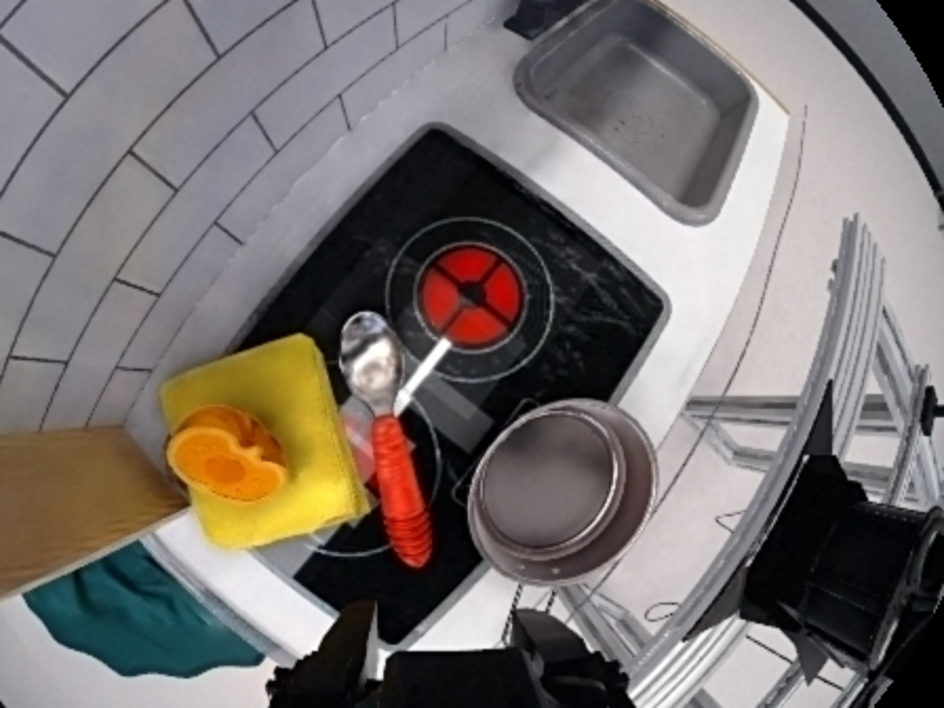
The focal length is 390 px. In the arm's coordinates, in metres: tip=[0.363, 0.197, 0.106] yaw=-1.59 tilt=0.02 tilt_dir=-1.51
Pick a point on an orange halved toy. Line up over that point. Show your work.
Orange halved toy: at (230, 449)
Spot straight below the gripper: (439, 547)
Gap right in the image ≈ -0.092 m
Gap up in the image ≈ 0.059 m
Image right, in the arm's axes = (cos(yaw), sin(yaw)) = (cos(-1.59), sin(-1.59)) = (-0.019, -1.000)
Image up, in the arm's axes = (-sin(yaw), cos(yaw)) = (1.000, -0.019)
Move = gap right * image right + gap up * image up = -0.092 * (-0.019, -1.000) + 0.059 * (1.000, -0.019) = (0.061, 0.091) m
New position = tip + move = (0.363, 0.197) + (0.061, 0.091) = (0.424, 0.288) m
Distance to move = sqrt(0.061^2 + 0.091^2) = 0.110 m
Lined up before the move (within 0.02 m)? 0.110 >= 0.02, so no
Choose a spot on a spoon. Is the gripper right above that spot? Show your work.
Spoon: at (363, 369)
Spot straight below the gripper: (439, 547)
Gap right in the image ≈ -0.039 m
Gap up in the image ≈ 0.096 m
Image right, in the arm's axes = (cos(yaw), sin(yaw)) = (cos(-1.59), sin(-1.59)) = (-0.019, -1.000)
Image up, in the arm's axes = (-sin(yaw), cos(yaw)) = (1.000, -0.019)
Move = gap right * image right + gap up * image up = -0.039 * (-0.019, -1.000) + 0.096 * (1.000, -0.019) = (0.097, 0.037) m
New position = tip + move = (0.363, 0.197) + (0.097, 0.037) = (0.460, 0.234) m
Distance to move = sqrt(0.097^2 + 0.037^2) = 0.104 m
Lined up (within 0.02 m)? 0.104 >= 0.02, so no
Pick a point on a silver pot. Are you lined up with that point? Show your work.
Silver pot: at (565, 513)
Spot straight below the gripper: (439, 547)
Gap right in the image ≈ 0.070 m
Gap up in the image ≈ 0.017 m
Image right, in the arm's axes = (cos(yaw), sin(yaw)) = (cos(-1.59), sin(-1.59)) = (-0.019, -1.000)
Image up, in the arm's axes = (-sin(yaw), cos(yaw)) = (1.000, -0.019)
Move = gap right * image right + gap up * image up = 0.070 * (-0.019, -1.000) + 0.017 * (1.000, -0.019) = (0.016, -0.070) m
New position = tip + move = (0.363, 0.197) + (0.016, -0.070) = (0.379, 0.127) m
Distance to move = sqrt(0.016^2 + (-0.070)^2) = 0.072 m
Lined up (within 0.02 m)? 0.072 >= 0.02, so no
